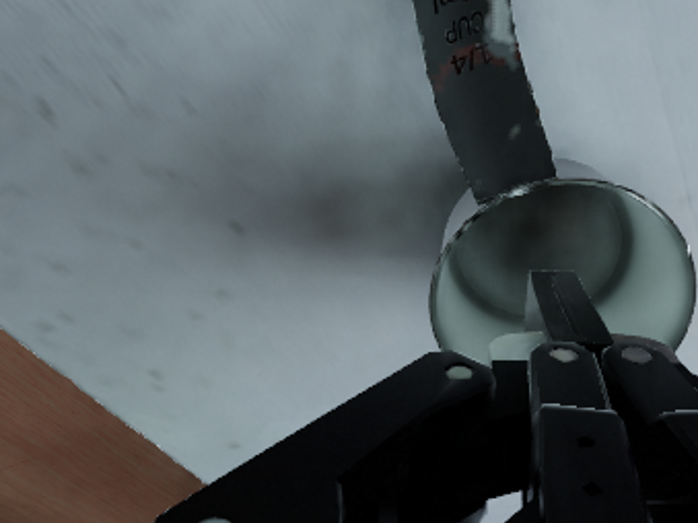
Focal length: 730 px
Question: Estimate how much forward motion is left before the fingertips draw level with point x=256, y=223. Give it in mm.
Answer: 16 millimeters

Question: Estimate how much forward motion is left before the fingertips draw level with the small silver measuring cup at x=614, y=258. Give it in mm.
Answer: 18 millimeters

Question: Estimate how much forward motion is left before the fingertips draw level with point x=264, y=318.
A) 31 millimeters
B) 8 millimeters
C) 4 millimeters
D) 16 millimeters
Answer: A

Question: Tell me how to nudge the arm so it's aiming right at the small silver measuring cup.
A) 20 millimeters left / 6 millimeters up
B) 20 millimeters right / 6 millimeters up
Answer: B

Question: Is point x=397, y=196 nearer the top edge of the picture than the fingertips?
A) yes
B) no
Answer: A

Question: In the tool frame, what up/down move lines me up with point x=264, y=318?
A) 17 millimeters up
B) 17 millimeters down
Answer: B

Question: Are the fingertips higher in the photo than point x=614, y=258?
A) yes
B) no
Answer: B

